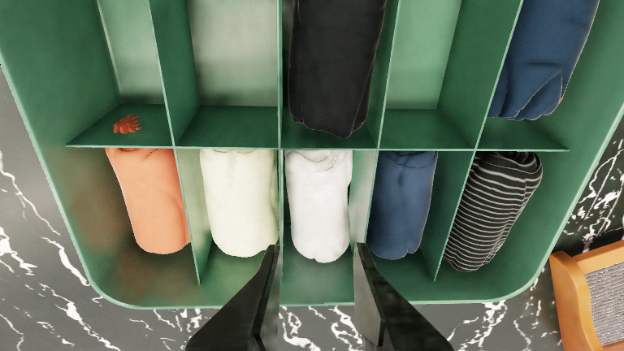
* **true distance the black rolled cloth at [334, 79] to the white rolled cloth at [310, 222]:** 4 inches
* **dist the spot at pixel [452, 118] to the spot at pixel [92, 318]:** 16 inches
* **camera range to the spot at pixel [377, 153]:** 8 inches
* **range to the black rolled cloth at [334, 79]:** 7 inches
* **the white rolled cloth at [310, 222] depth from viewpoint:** 10 inches
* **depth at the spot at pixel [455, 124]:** 9 inches
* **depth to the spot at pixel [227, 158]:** 9 inches
